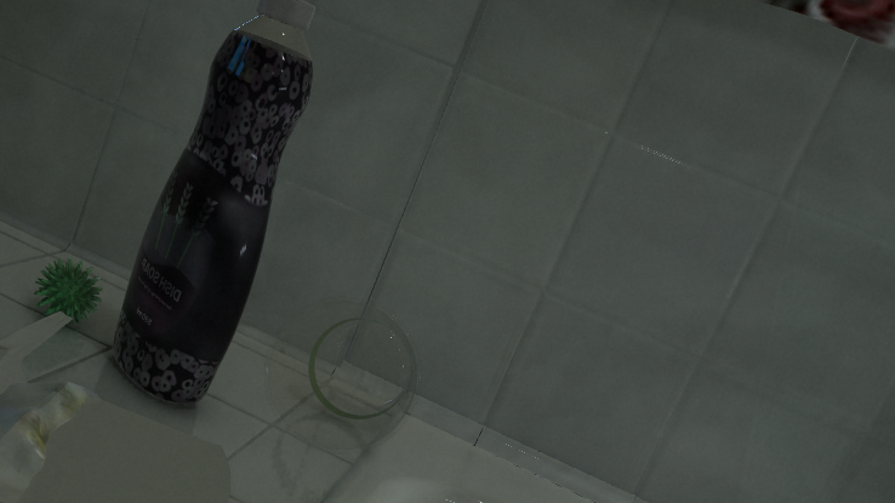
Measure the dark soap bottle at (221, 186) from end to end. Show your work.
True span ≈ 21.9 cm
Edges: (152, 395), (277, 20)
Apparent span = sqrt((277 - 152)^2 + (395 - 20)^2) = 395 px
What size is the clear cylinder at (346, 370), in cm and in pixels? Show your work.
True span ≈ 9.3 cm
Edges: (287, 430), (398, 319)
Apparent span = sqrt((398 - 287)^2 + (430 - 319)^2) = 157 px
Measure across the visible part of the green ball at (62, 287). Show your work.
True span ≈ 3.5 cm
Edges: (36, 281), (93, 294)
Apparent span = sqrt((93 - 36)^2 + (294 - 281)^2) = 58 px
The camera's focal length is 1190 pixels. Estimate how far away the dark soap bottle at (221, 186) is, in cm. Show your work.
Distance from the camera = focal length * true span / apparent span = 1190 * 21.9 / 395 = 66.0 cm
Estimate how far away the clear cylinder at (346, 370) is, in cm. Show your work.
Distance from the camera = focal length * true span / apparent span = 1190 * 9.3 / 157 = 70.5 cm
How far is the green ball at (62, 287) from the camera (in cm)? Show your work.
Distance from the camera = focal length * true span / apparent span = 1190 * 3.5 / 58 = 71.8 cm
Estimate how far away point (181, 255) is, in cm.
66.5
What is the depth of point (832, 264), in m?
0.735
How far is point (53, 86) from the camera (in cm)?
86.7
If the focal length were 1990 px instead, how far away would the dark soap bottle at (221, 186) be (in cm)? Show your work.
Distance from the camera = focal length * true span / apparent span = 1990 * 21.9 / 395 = 110.3 cm
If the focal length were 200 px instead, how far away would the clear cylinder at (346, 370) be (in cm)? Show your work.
Distance from the camera = focal length * true span / apparent span = 200 * 9.3 / 157 = 11.8 cm
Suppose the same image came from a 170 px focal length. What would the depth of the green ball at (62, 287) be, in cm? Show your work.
Distance from the camera = focal length * true span / apparent span = 170 * 3.5 / 58 = 10.3 cm
